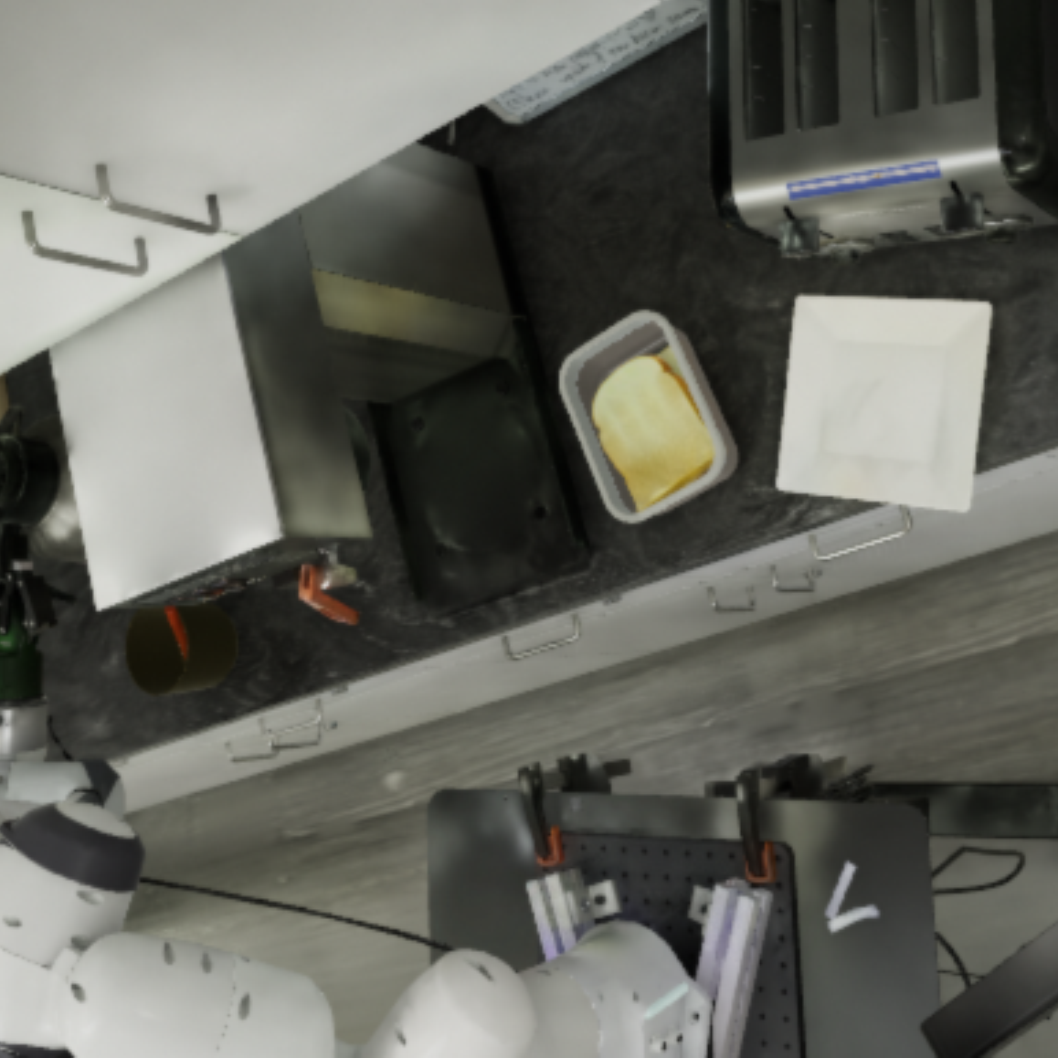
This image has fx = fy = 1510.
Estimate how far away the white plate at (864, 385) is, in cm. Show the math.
Actual size ≈ 18.1 cm
Opposite edges: (872, 501), (894, 298)
Size in pixels = √((894 − 872)² + (501 − 298)²) = 204 px
Distance = focal length × actual size / size in pixels = 1510 × 18.1 / 204 = 134.0 cm
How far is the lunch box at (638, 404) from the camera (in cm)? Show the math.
Actual size ≈ 18.6 cm
Opposite edges: (605, 329), (682, 501)
Size in pixels = √((682 − 605)² + (501 − 329)²) = 188 px
Distance = focal length × actual size / size in pixels = 1510 × 18.6 / 188 = 149.4 cm
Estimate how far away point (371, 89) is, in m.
1.019
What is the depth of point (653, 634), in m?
2.086
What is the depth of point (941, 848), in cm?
216.1
